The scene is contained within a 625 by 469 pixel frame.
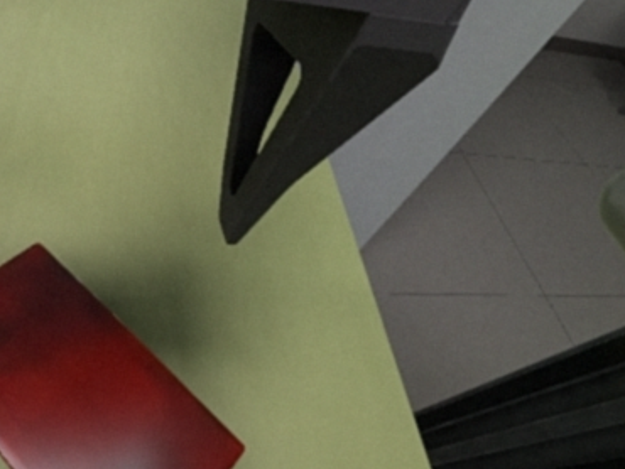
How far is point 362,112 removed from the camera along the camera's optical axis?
9.1 centimetres

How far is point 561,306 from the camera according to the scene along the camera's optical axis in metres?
1.580

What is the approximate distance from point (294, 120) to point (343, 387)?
0.233m

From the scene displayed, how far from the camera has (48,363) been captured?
0.185 metres

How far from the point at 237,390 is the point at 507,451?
0.311 meters

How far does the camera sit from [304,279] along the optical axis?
326 mm

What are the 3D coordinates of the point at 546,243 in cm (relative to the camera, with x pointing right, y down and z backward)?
(73.6, 2.3, -173.7)

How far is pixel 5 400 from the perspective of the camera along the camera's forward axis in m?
0.170

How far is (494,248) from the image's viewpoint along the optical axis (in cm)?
161.9

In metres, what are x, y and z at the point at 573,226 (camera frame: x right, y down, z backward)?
(0.870, -0.036, -1.853)

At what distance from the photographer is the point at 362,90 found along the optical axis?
85mm

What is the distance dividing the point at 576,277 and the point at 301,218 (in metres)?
1.567

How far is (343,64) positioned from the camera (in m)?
0.078
